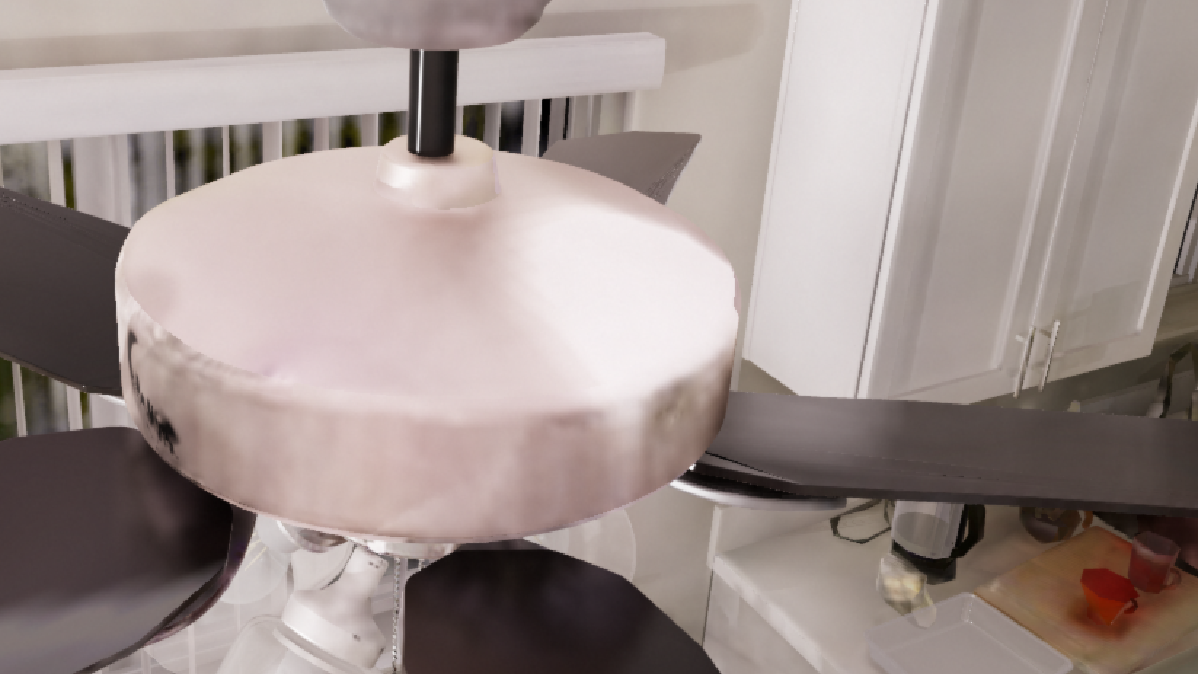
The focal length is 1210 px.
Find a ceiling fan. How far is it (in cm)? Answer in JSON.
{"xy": [303, 339], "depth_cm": 46.1}
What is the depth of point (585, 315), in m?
0.487
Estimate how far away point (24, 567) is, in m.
0.482
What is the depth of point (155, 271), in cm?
52.1
